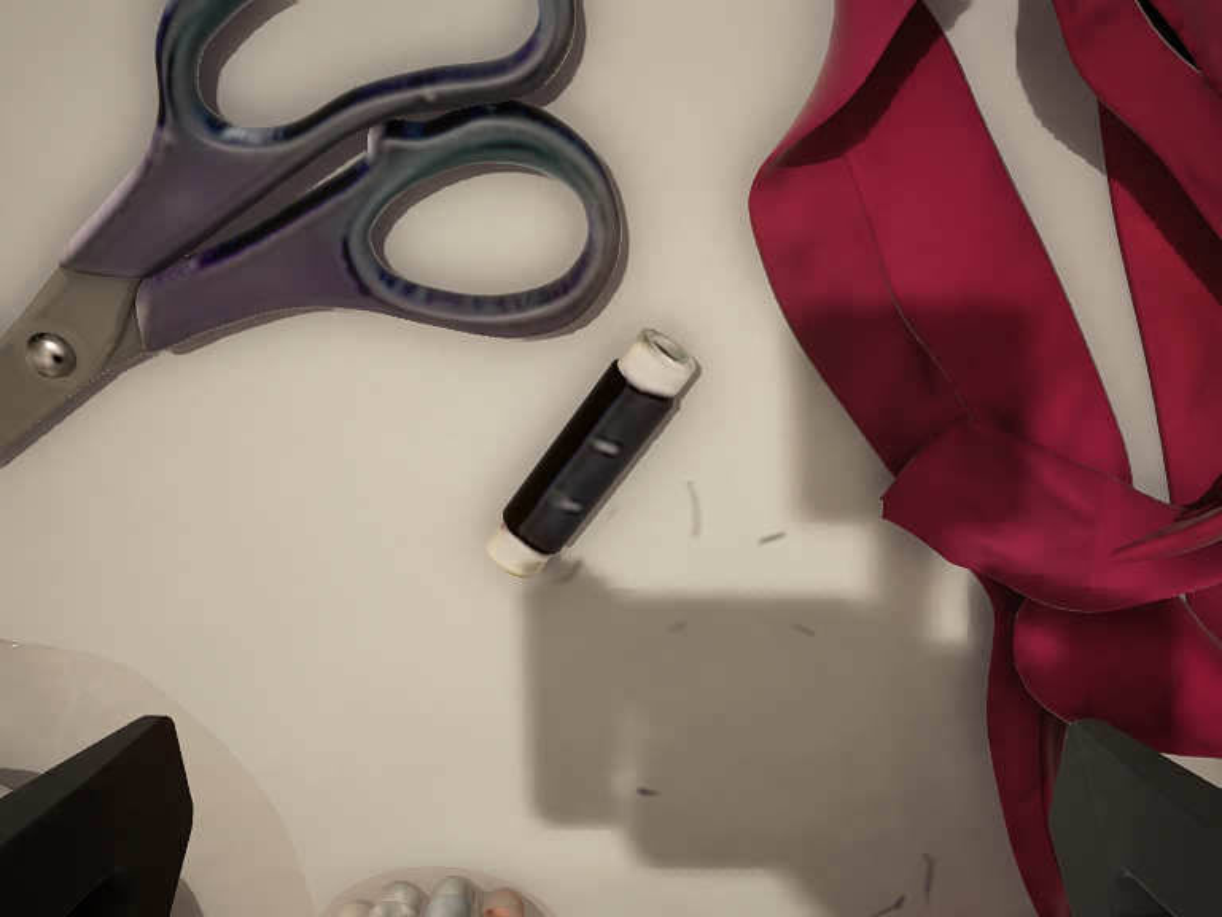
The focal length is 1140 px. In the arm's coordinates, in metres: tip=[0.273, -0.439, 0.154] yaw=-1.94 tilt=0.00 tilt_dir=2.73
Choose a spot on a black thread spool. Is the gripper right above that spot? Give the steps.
Black thread spool: at (532, 537)
Where the gripper would land: (619, 307)
Gap right in the picture ~ -0.019 m
Gap up in the picture ~ -0.047 m
Picture right, in the arm's axes = (cos(yaw), sin(yaw)) = (cos(-1.94), sin(-1.94)) = (-0.361, -0.933)
Picture up, in the arm's axes = (-sin(yaw), cos(yaw)) = (0.933, -0.361)
Move = gap right * picture right + gap up * picture up = -0.019 * (-0.361, -0.933) + (-0.047) * (0.933, -0.361) = (-0.037, 0.035) m
New position = tip + move = (0.273, -0.439) + (-0.037, 0.035) = (0.236, -0.404) m
Distance to move = sqrt((-0.037)**2 + 0.035**2) = 0.051 m
Lined up (within 0.02 m)? 0.051 >= 0.02, so no
